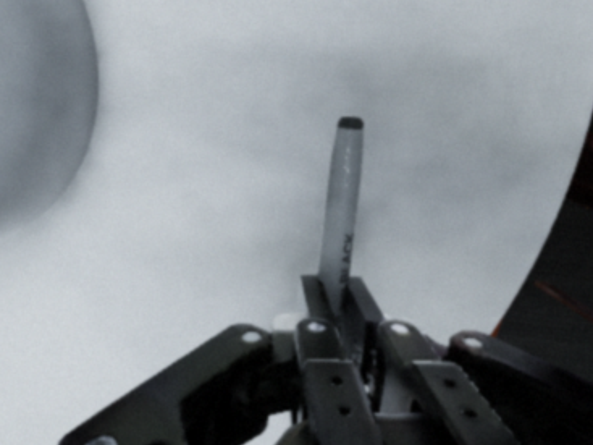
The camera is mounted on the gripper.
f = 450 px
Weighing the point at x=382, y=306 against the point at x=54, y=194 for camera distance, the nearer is the point at x=54, y=194.
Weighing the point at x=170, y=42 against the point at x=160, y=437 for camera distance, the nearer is the point at x=160, y=437.
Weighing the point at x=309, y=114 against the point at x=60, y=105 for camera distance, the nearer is the point at x=60, y=105.
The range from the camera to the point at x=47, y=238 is 20.7 centimeters.
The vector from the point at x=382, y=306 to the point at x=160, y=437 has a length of 16.6 centimeters.
